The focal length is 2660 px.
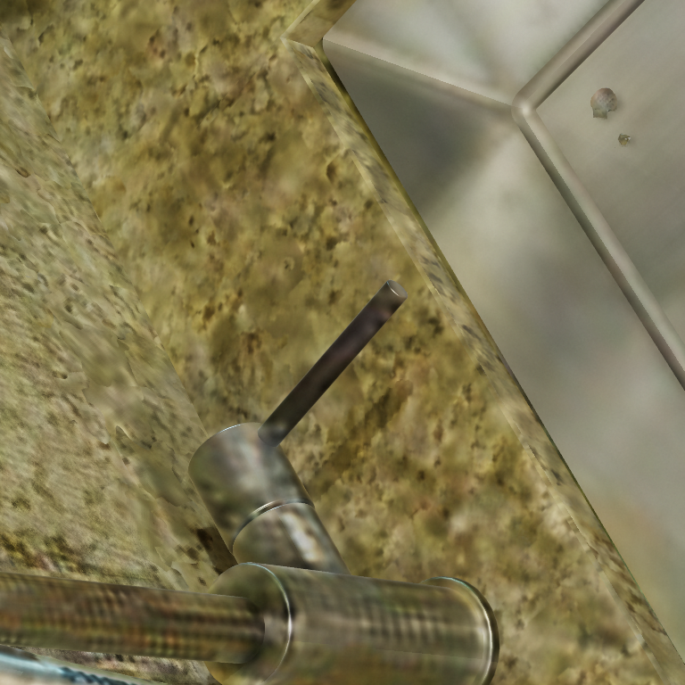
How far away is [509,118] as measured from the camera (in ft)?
3.935

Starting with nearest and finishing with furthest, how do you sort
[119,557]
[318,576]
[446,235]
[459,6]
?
[318,576] < [119,557] < [446,235] < [459,6]

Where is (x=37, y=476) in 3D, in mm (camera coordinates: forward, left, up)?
(986, 113, -50)

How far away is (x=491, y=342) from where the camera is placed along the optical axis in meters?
1.024

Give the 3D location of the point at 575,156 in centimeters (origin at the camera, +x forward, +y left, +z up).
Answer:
(118.6, -10.4, 8.3)

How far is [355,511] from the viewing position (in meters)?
1.032

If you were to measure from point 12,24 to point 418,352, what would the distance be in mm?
298

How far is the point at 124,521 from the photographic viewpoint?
3.298ft

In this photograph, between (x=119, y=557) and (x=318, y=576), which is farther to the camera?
(x=119, y=557)

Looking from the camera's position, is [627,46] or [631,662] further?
[627,46]

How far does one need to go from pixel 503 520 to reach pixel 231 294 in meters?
0.174

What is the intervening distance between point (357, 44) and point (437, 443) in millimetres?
201

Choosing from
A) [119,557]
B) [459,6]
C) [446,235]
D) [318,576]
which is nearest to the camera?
[318,576]

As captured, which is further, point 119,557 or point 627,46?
point 627,46

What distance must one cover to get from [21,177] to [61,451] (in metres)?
0.168

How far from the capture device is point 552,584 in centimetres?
96.5

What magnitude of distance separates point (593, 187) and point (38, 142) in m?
0.245

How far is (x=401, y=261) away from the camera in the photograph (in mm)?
1035

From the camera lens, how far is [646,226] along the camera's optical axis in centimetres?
115.6

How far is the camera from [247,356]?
1.082 metres

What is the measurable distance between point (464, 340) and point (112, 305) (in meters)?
0.173

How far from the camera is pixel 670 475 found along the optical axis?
3.443 ft

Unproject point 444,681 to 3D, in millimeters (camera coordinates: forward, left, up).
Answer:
(963, -37, -123)
